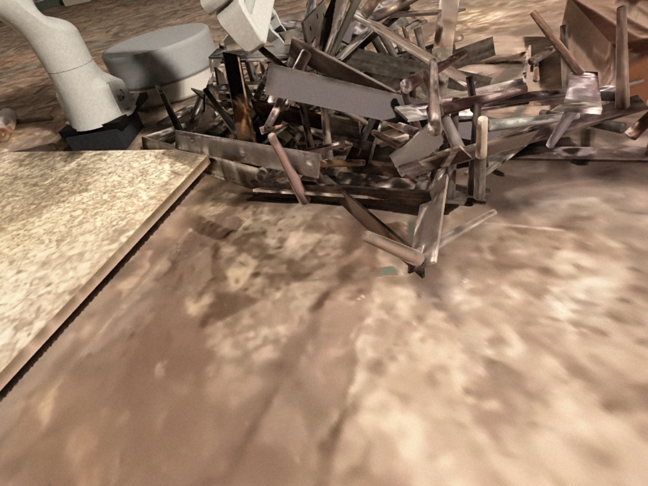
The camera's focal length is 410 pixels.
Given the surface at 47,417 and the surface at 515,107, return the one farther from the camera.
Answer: The surface at 515,107.
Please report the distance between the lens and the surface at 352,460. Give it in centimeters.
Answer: 39.5 cm.
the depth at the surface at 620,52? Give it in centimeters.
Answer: 56.0 cm.
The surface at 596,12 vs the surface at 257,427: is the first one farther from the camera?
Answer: Yes.
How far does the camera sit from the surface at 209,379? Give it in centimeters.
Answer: 50.0 cm.
